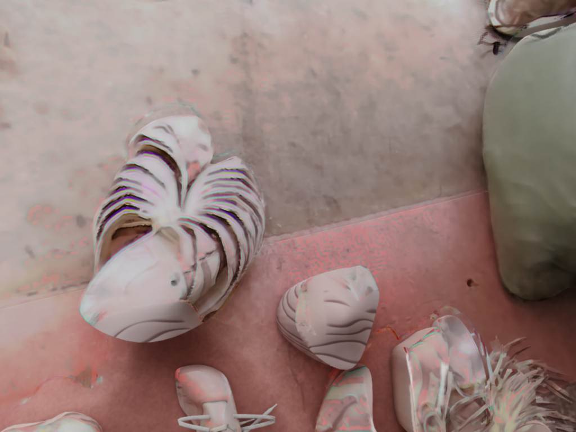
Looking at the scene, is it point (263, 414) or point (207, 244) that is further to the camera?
point (263, 414)

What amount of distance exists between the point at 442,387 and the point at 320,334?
9.65 inches

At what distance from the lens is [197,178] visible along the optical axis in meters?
0.916

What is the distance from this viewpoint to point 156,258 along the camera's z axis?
752mm

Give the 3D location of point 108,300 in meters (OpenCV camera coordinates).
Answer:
(-0.313, 0.148, 0.736)

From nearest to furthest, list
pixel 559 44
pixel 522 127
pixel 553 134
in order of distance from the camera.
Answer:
pixel 553 134 → pixel 522 127 → pixel 559 44

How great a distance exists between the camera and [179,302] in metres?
0.724

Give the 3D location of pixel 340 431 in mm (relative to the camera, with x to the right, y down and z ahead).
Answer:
(94, 385, 754)

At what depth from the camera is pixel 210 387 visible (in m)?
0.758

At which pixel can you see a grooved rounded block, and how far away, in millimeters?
(305, 318), 756 millimeters

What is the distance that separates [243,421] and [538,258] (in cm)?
68.7

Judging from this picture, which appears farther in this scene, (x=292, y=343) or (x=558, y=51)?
(x=558, y=51)

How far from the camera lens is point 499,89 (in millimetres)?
1122

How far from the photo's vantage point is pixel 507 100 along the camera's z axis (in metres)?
1.064

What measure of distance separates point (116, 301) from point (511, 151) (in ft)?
2.971

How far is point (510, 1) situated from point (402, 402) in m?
1.242

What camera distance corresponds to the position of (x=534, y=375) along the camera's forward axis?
3.035ft

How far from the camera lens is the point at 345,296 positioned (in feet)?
2.502
